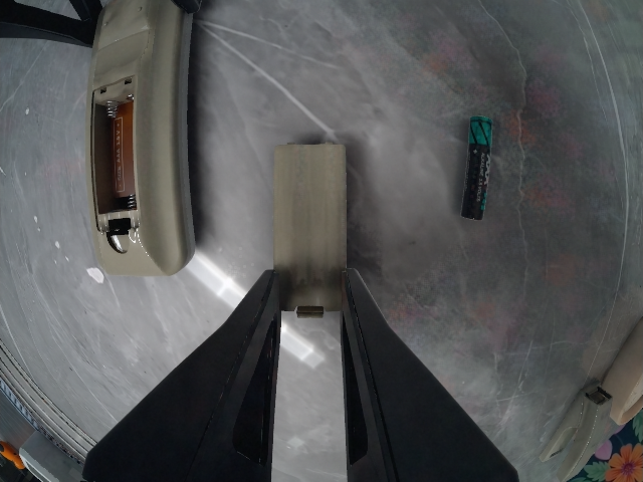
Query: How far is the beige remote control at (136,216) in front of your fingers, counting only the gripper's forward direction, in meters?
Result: Estimated 0.008 meters.
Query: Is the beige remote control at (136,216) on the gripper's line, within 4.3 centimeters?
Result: No.
